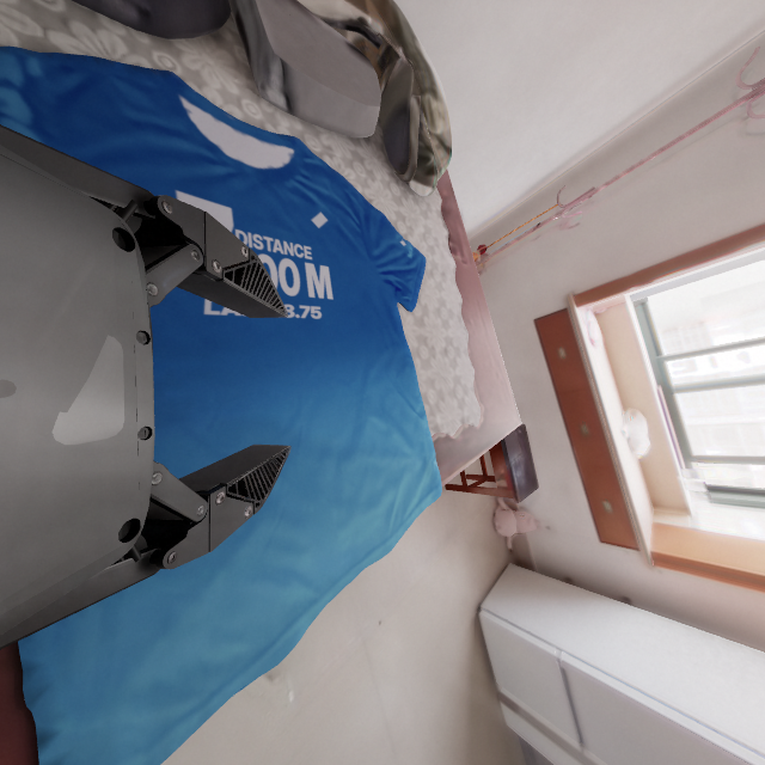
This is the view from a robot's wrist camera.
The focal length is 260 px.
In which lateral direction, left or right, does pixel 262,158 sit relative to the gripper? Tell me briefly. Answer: Hmm, left.
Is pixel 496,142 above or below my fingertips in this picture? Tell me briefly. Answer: In the picture, pixel 496,142 is above the fingertips.
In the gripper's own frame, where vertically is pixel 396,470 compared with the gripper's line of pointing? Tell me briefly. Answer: Approximately 0.154 m down.
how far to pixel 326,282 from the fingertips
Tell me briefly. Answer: My estimate: 0.282 m.
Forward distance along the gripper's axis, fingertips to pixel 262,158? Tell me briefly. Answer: About 0.195 m along the axis.
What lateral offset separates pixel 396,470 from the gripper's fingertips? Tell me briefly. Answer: 0.079 m to the right or so.
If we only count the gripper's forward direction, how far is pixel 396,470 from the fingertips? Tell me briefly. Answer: Roughly 0.250 m.
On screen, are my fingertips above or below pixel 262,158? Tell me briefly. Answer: The fingertips appear below pixel 262,158 in the picture.
